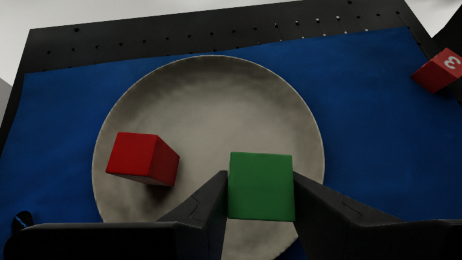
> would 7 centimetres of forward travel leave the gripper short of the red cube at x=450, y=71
yes
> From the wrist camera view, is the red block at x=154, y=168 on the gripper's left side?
yes
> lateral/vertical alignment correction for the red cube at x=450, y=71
21.5 centimetres to the right and 5.8 centimetres up in the gripper's own frame.
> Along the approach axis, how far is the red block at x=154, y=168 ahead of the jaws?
2.9 centimetres or so.
